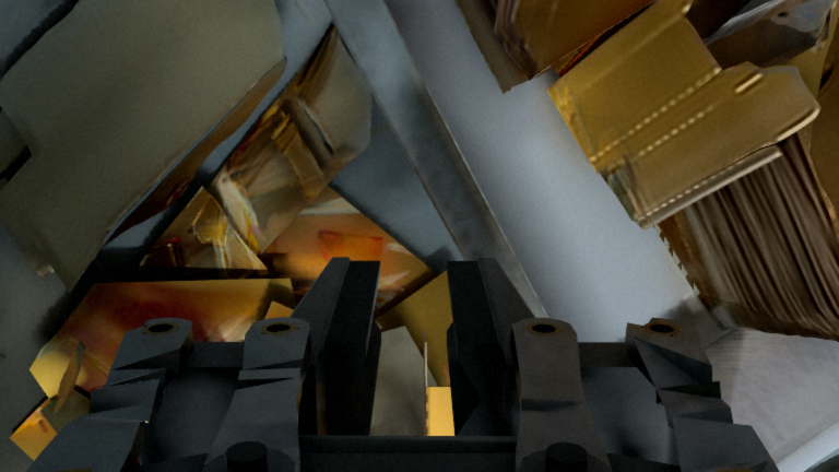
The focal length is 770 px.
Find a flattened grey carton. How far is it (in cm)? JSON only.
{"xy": [186, 57], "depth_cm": 29.5}
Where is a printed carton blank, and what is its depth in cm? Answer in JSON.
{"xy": [295, 153], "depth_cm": 32.5}
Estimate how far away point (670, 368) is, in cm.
11.8
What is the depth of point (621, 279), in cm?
39.6
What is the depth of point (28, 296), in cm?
32.5
